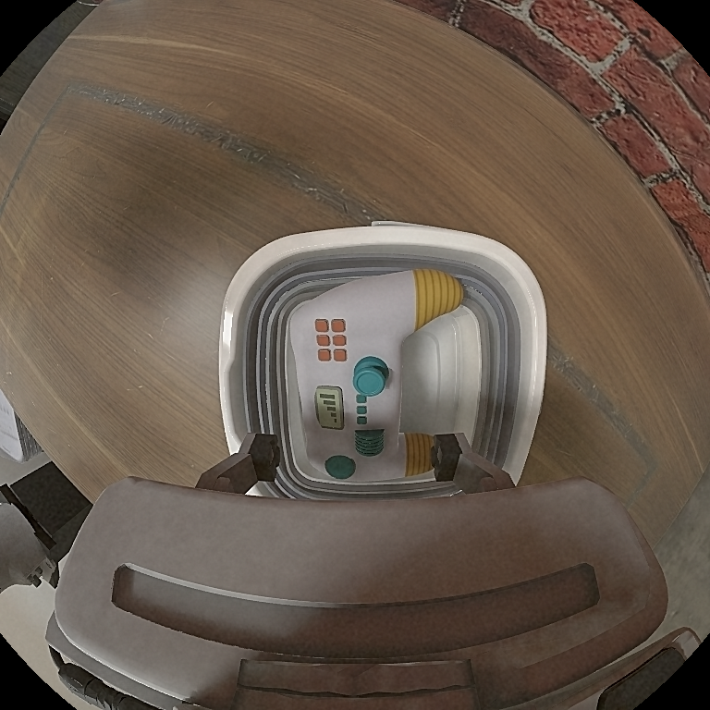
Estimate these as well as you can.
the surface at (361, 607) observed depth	6 cm
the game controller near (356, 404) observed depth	19 cm
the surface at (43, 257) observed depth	23 cm
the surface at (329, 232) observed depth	19 cm
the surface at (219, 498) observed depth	9 cm
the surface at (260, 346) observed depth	21 cm
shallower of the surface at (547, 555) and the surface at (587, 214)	The surface at (547, 555)
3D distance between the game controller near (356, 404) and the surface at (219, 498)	11 cm
